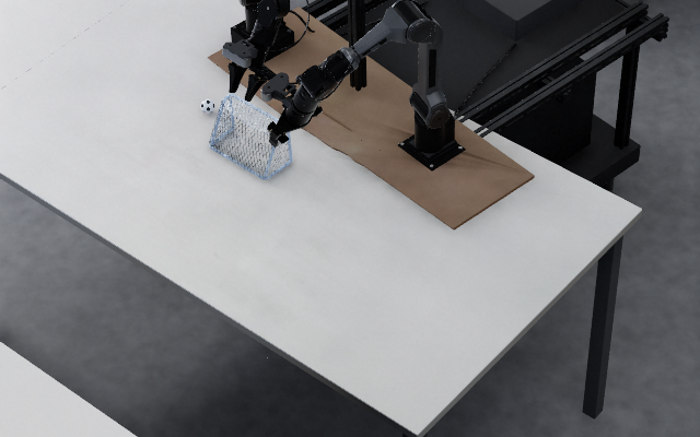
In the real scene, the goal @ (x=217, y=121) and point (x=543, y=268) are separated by 0.87 metres, point to point.
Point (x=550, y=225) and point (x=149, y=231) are 0.93 metres apart.
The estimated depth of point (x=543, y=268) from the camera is 4.02 metres.
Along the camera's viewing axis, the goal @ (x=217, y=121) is 4.29 metres out.
